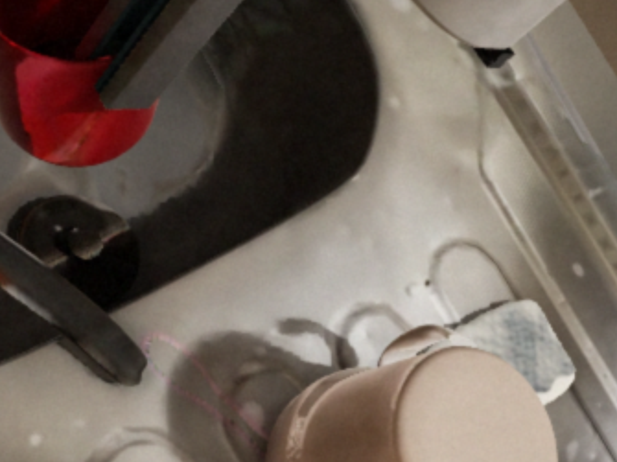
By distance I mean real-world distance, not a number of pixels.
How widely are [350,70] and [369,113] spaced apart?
0.034 meters

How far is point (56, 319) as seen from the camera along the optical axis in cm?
35.1

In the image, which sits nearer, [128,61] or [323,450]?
[128,61]

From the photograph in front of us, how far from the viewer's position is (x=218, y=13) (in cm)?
28.4

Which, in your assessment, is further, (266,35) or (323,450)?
(266,35)

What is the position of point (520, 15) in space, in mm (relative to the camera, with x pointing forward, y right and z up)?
(222, 47, 48)

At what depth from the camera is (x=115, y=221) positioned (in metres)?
0.488

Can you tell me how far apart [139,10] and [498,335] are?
0.786 ft

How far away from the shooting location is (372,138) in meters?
0.472

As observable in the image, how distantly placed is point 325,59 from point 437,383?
24.9 centimetres

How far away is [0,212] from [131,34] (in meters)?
0.208

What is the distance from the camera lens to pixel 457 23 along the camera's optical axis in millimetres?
218

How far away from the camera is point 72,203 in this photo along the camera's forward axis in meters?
0.481

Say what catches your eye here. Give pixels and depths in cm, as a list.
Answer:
- black handled utensil (6, 256): 34.7 cm

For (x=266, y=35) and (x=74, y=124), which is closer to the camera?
(x=74, y=124)

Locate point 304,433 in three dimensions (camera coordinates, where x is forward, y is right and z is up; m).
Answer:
(0.360, -0.001, -0.078)

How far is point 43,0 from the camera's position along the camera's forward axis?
353mm

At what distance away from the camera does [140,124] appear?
1.139 feet
